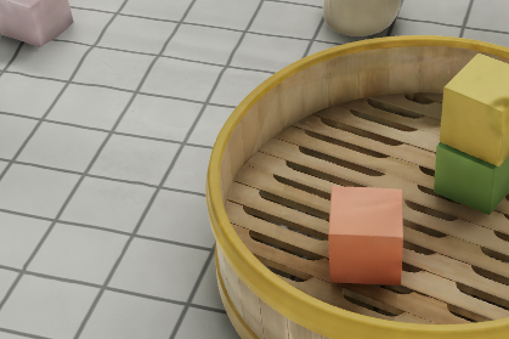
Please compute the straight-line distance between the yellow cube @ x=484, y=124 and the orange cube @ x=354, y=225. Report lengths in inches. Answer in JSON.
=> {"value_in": 3.2}
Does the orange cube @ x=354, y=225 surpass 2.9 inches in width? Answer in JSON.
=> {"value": false}
